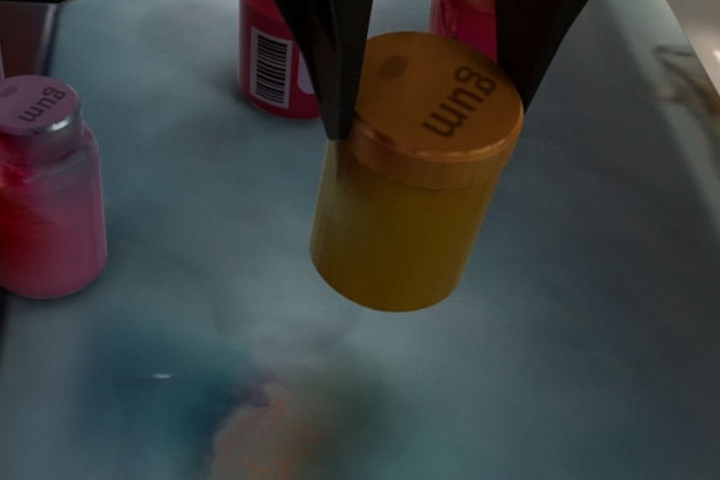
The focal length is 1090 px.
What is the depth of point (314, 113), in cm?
57.0
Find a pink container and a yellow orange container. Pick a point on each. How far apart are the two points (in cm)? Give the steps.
Pink container: pixel (33, 228), depth: about 42.6 cm
Yellow orange container: pixel (349, 241), depth: about 38.5 cm
Offset across the image: about 12.8 cm
Depth offset = 42.6 - 38.5 = 4.1 cm
Distance = sqrt(offset across the image^2 + depth offset^2) = sqrt(12.8^2 + 4.1^2) = 13.4 cm
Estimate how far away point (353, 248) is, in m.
0.386
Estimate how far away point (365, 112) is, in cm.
35.2
